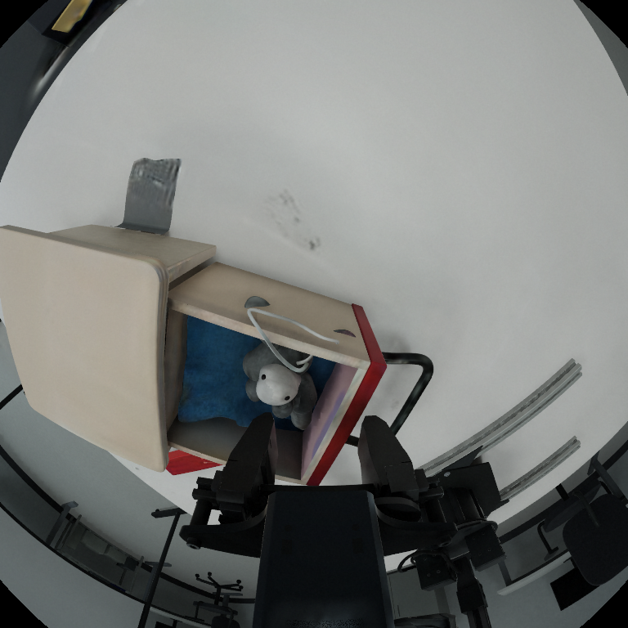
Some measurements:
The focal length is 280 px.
Distance of the grey plush toy at 262,363 from the lens? Round it. It's roughly 16 cm from the lens.
Measure how far the grey plush toy at 262,363 and the wooden cabinet at 93,315 are from each other. Round it. Somewhere around 10 cm.
Let me know whether the point at 396,369 is farther from the camera than 50 cm. Reply YES or NO. NO
how far away is the wooden cabinet at 93,315 from the camera in this shot
Round it. About 12 cm from the camera.
Determine whether the point at 517,163 or the point at 320,16 is closer to the camera. Pretty sure it's the point at 320,16.
What's the straight distance from the point at 484,82 over to the point at 175,343? Round it. Looks like 31 cm.
How far is the point at 484,82 from where the picture was taken? Round it. That's 15 cm.
